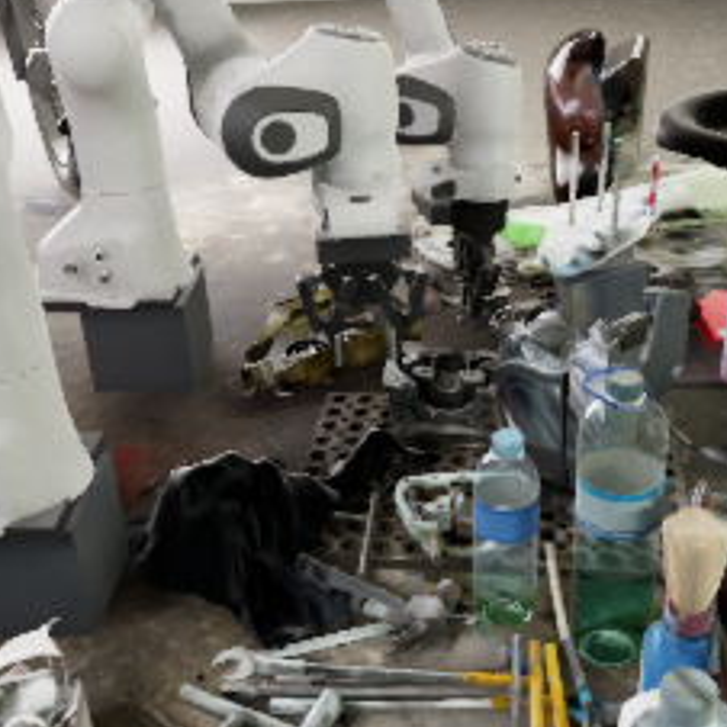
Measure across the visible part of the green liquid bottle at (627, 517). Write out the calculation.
Physical span ≈ 7.2 cm
Edge pixels: (576, 516), (658, 519)
Span in pixels = sqrt((658 - 576)^2 + (519 - 516)^2) = 82 px
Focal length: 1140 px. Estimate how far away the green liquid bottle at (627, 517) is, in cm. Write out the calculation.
Distance from the camera = focal length * physical span / span in pixels = 1140 * 7.2 / 82 = 100.1 cm
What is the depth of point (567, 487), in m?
1.330
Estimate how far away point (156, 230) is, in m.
1.495
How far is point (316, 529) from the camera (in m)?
1.247
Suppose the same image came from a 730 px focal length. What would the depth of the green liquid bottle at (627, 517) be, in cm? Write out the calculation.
Distance from the camera = focal length * physical span / span in pixels = 730 * 7.2 / 82 = 64.1 cm
